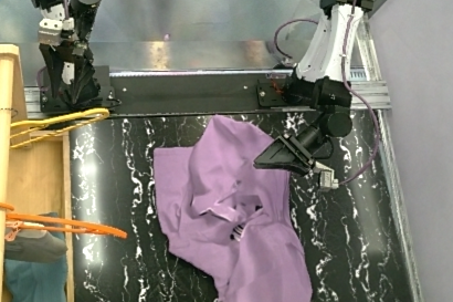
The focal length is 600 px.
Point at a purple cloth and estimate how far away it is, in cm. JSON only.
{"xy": [201, 226], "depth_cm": 153.0}
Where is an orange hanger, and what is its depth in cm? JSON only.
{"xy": [10, 217], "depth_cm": 102.9}
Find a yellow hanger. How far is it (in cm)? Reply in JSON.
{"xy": [17, 125], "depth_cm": 110.3}
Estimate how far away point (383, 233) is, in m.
1.65
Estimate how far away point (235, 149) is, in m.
1.64
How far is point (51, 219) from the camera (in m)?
1.03
